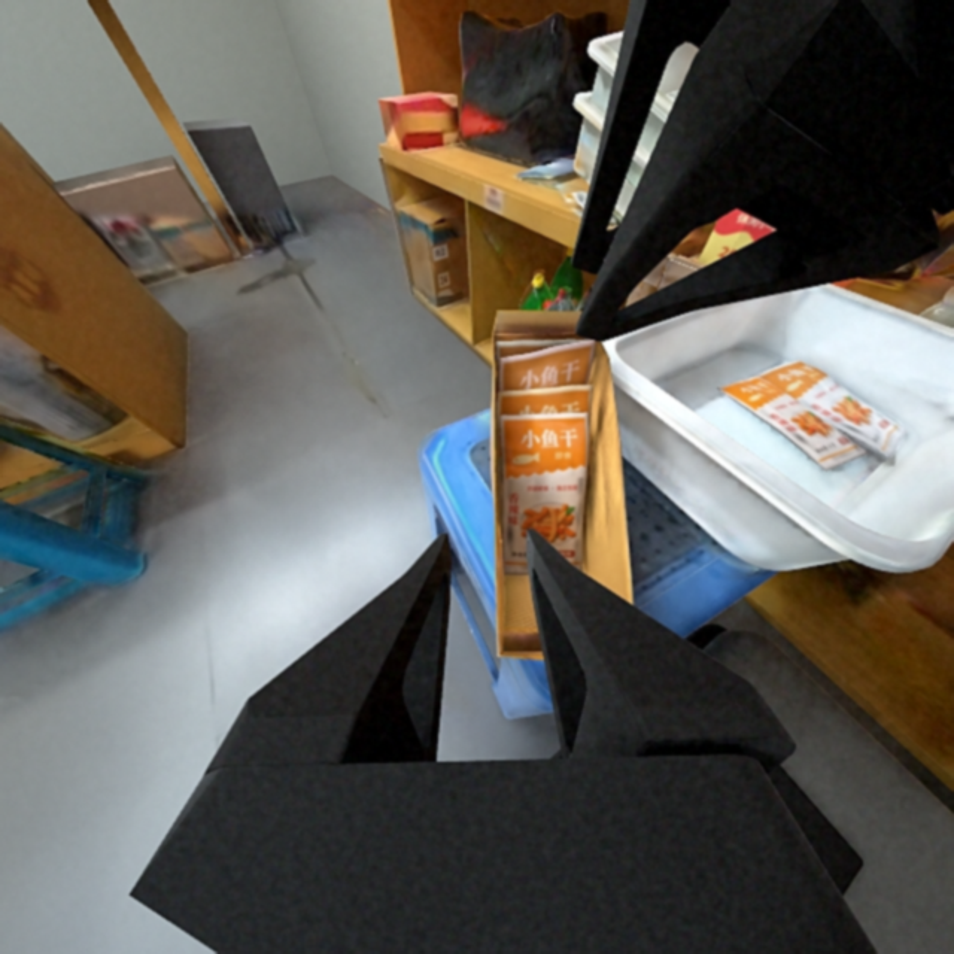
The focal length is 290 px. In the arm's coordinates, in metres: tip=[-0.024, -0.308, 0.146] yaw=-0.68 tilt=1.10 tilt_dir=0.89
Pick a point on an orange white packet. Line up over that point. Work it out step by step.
Orange white packet: pixel (862, 419)
Where the gripper would land: (491, 601)
Error right in the image ≈ 0.380 m
Error up in the image ≈ 0.154 m
Image right, in the arm's axes = (cos(yaw), sin(yaw)) = (cos(-0.68), sin(-0.68)) = (0.778, -0.629)
Image up, in the arm's axes = (-sin(yaw), cos(yaw)) = (0.629, 0.778)
Move = error right * image right + error up * image up = 0.380 * (0.778, -0.629) + 0.154 * (0.629, 0.778) = (0.393, -0.119) m
Target = tip + move = (-0.024, -0.308) + (0.393, -0.119) = (0.369, -0.427) m
Length of the move = sqrt(0.393^2 + (-0.119)^2) = 0.411 m
Already lined up (within 0.02 m)? 0.411 >= 0.02, so no
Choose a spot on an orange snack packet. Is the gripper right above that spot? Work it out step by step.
Orange snack packet: pixel (556, 368)
Where the gripper would land: (491, 601)
Error right in the image ≈ 0.052 m
Error up in the image ≈ 0.126 m
Image right, in the arm's axes = (cos(yaw), sin(yaw)) = (cos(-0.68), sin(-0.68)) = (0.778, -0.629)
Image up, in the arm's axes = (-sin(yaw), cos(yaw)) = (0.629, 0.778)
Move = error right * image right + error up * image up = 0.052 * (0.778, -0.629) + 0.126 * (0.629, 0.778) = (0.120, 0.065) m
Target = tip + move = (-0.024, -0.308) + (0.120, 0.065) = (0.096, -0.243) m
Length of the move = sqrt(0.120^2 + 0.065^2) = 0.136 m
Lined up (within 0.02 m)? 0.136 >= 0.02, so no
